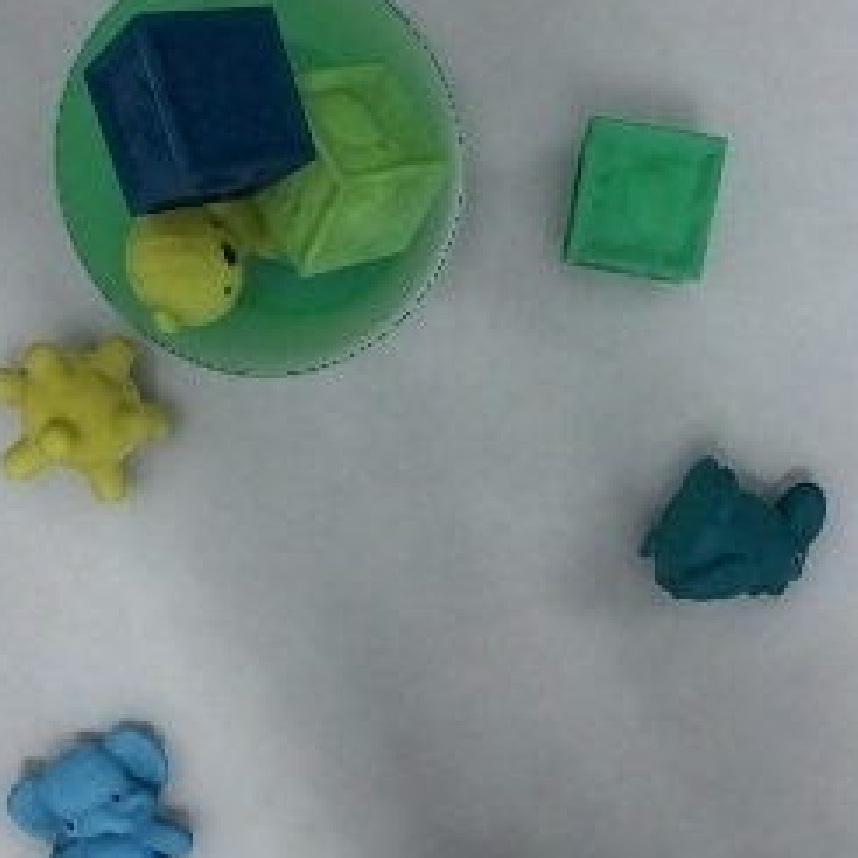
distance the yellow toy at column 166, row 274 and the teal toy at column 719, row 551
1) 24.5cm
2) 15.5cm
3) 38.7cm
1) 24.5cm
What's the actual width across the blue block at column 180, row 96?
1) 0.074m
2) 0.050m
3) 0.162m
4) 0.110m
1) 0.074m
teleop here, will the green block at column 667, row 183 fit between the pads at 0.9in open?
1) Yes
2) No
2) No
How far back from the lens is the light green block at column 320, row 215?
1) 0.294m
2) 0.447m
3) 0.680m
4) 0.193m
2) 0.447m
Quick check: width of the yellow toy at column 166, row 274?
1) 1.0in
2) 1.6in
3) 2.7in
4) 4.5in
2) 1.6in
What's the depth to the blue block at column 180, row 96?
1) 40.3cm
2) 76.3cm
1) 40.3cm
